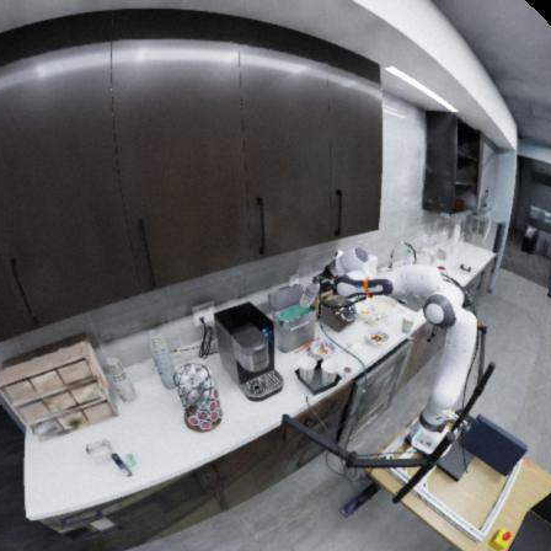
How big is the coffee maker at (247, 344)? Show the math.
Physical span ≈ 36.7 cm
Opposite edges: (241, 304), (253, 378)
Span in pixels = √((253 - 241)² + (378 - 304)²) = 75 px
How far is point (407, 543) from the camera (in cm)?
100.3
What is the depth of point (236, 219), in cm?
97.0
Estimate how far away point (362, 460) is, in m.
0.661
